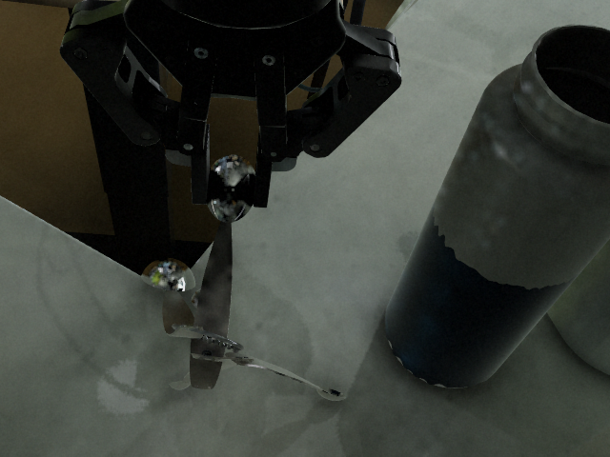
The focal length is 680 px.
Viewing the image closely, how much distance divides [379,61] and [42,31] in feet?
5.85

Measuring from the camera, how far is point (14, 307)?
1.236ft

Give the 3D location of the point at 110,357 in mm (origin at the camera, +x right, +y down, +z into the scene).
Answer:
(-105, 69, 366)

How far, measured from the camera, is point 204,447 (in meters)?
0.34

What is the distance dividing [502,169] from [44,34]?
5.976 feet

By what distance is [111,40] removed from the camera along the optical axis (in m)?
0.26

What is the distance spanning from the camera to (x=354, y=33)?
26.7cm

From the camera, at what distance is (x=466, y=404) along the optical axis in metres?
0.37

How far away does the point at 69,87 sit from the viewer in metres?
1.72

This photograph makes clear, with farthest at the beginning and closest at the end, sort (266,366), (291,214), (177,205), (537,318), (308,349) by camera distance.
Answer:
(177,205)
(291,214)
(308,349)
(537,318)
(266,366)

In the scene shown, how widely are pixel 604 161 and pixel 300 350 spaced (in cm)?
20.5

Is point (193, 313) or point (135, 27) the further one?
point (193, 313)

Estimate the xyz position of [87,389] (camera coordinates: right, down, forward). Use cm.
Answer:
(-11.3, 8.4, 35.5)

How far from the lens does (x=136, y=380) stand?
1.183 ft

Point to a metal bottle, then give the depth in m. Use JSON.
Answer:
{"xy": [583, 151], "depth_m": 0.229}

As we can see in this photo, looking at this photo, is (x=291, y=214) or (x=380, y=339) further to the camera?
(x=291, y=214)

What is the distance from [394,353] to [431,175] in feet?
0.47

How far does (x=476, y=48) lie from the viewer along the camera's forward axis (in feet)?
1.83
